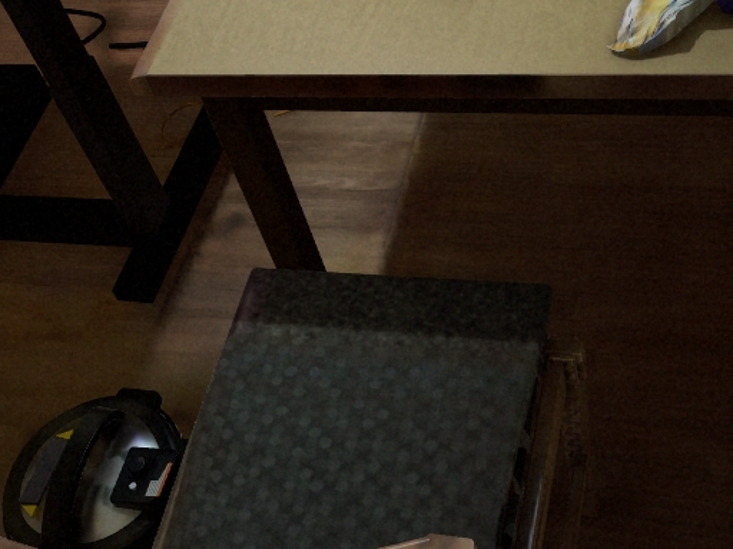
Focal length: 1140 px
How far off is pixel (463, 232) from whoever took this picture?
Answer:
approximately 2.1 m
Compare pixel (473, 243) with pixel (521, 288): which one is closer to the camera?
Answer:
pixel (521, 288)
Of pixel (258, 399) and pixel (186, 192), which one is farther from the camera?
Answer:
pixel (186, 192)
For my depth test, please say which of pixel (206, 329) and pixel (557, 519) is the farther object.
Answer:
pixel (206, 329)
